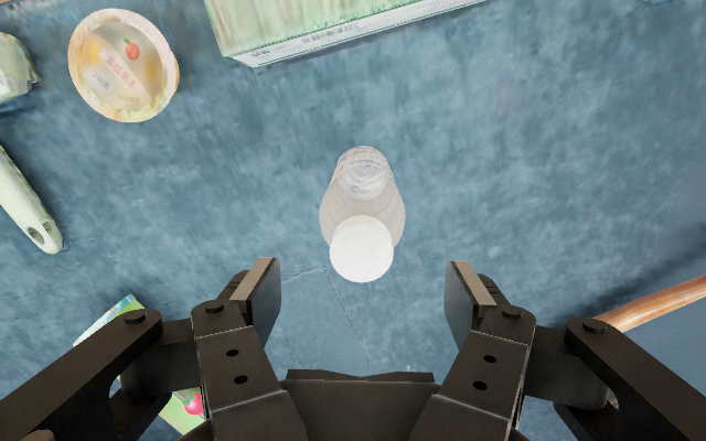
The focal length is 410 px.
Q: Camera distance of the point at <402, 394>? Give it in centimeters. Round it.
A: 8 cm
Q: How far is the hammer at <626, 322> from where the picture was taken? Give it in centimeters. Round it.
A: 42 cm
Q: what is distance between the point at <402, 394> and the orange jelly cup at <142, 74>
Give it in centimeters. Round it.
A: 37 cm
